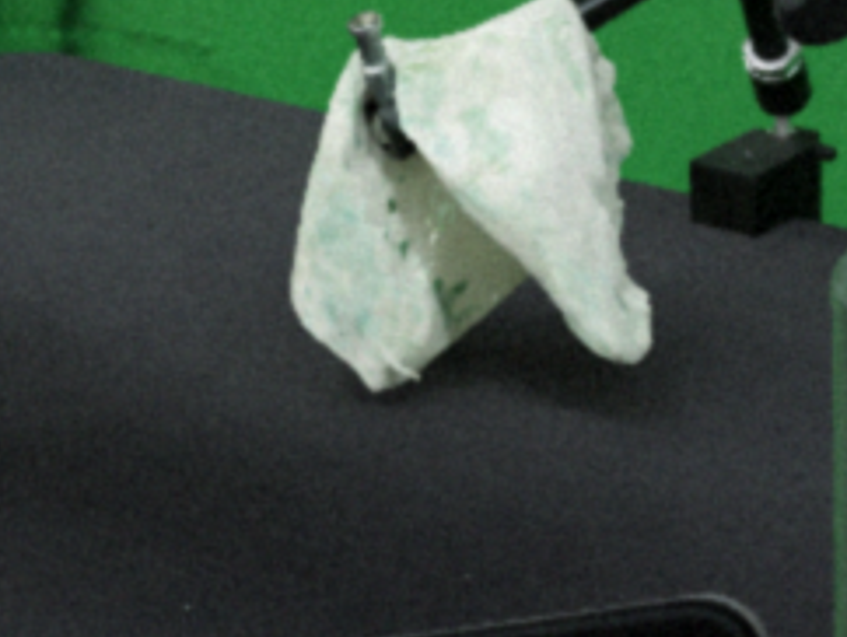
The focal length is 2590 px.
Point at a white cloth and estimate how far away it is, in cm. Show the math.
Position in the image: (526, 148)
Edge pixels: (301, 210), (618, 175)
Size in the image = √((618 - 301)² + (210 - 175)²) = 319 px
Physical size ≈ 14.4 cm
Distance from the camera = focal length × physical size / size in the image = 2590 × 14.4 / 319 = 116.9 cm
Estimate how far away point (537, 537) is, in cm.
107.4
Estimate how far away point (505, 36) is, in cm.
115.1
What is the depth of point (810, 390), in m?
1.205
